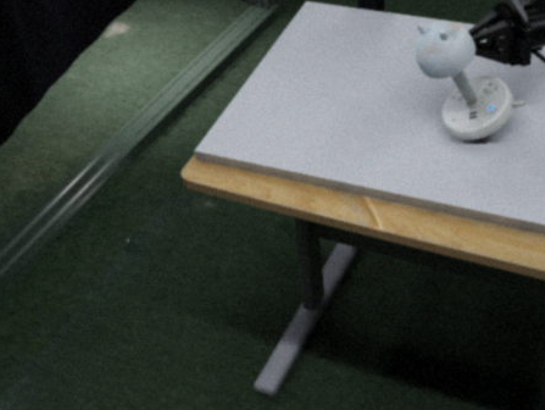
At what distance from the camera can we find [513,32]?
1478 millimetres

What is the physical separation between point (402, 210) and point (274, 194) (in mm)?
205

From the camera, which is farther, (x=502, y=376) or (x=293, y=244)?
(x=293, y=244)

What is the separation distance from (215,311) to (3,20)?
1.01 metres

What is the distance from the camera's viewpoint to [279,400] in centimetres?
194.8

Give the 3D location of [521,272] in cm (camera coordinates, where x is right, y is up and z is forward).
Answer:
(35.8, -9.8, 139.2)

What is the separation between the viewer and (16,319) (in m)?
2.18

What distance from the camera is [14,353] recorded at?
210.8cm

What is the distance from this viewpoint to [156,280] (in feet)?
7.31

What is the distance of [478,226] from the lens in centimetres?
145.0

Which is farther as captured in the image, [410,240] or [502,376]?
[502,376]

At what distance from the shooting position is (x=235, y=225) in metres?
2.34

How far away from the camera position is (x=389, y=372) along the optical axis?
77.63 inches

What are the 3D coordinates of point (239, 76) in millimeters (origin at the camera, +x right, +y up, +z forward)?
(-94, 369, 2801)

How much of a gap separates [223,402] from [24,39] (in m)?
1.25

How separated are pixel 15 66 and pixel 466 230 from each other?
160.9cm
